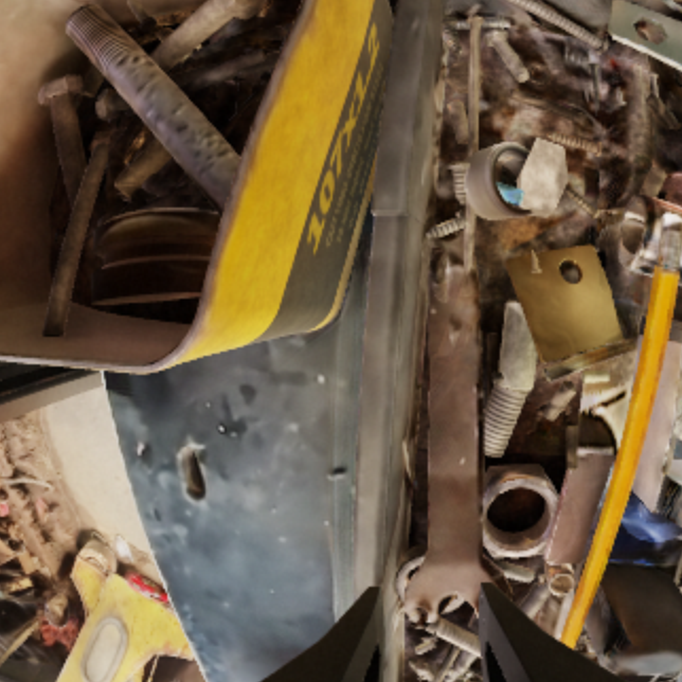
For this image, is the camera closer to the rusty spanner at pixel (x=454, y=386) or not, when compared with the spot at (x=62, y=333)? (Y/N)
N
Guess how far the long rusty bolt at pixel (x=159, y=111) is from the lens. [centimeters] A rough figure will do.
Looks like 13cm.
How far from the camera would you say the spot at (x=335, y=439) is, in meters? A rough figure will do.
Close to 0.19m.
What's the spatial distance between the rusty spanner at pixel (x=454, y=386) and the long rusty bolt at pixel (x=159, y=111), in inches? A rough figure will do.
The distance is about 5in.
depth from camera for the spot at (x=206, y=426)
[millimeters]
Depth: 207mm.
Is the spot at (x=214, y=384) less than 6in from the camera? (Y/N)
N
